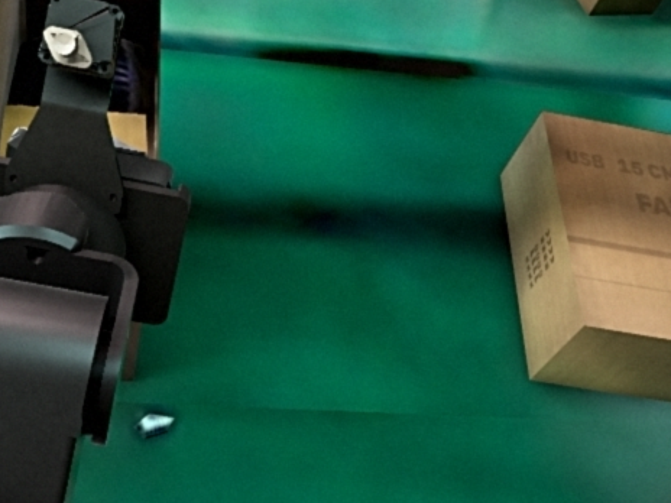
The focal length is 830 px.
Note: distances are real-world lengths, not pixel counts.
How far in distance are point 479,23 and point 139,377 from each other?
0.62 m

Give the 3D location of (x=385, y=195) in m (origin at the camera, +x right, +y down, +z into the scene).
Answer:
(0.047, -0.055, 0.819)

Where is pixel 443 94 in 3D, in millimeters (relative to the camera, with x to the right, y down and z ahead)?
(116, -174, 924)

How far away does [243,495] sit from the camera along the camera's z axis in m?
0.62

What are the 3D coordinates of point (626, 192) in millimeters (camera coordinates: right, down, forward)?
(252, -53, 762)

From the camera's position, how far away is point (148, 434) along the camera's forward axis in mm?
620

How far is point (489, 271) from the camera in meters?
0.80

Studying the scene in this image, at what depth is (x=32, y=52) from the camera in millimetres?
521

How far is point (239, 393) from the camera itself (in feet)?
2.17

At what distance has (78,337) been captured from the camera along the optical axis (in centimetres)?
25.0

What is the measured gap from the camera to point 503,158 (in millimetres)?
890

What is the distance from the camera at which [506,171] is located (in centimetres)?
85.9

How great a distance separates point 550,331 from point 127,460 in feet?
1.17

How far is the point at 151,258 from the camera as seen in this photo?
13.52 inches

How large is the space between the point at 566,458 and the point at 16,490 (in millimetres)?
552
